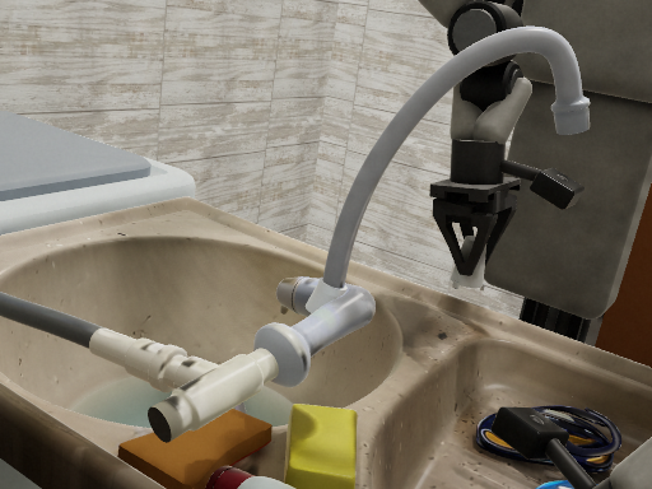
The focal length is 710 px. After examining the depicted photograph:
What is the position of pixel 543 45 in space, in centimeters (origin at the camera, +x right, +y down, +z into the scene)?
(14.6, -13.4, 47.6)

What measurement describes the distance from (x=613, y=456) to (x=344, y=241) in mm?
384

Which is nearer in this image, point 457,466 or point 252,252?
point 457,466

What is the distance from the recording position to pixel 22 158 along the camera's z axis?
1144 millimetres

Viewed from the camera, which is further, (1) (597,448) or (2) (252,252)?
(2) (252,252)

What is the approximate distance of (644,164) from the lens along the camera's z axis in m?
0.83

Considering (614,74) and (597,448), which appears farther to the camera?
(614,74)

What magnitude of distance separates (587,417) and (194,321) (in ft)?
1.71

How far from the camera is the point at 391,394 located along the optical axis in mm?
659

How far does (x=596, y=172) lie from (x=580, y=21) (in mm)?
178

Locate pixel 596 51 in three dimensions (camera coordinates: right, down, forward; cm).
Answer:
(30.4, -21.7, 79.7)

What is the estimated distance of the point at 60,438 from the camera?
502mm

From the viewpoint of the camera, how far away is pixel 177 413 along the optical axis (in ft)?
1.35

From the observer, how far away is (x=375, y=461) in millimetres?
581

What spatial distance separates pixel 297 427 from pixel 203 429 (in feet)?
0.23

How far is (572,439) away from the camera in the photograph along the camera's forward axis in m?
0.71

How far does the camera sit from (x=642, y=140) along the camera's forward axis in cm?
81.8
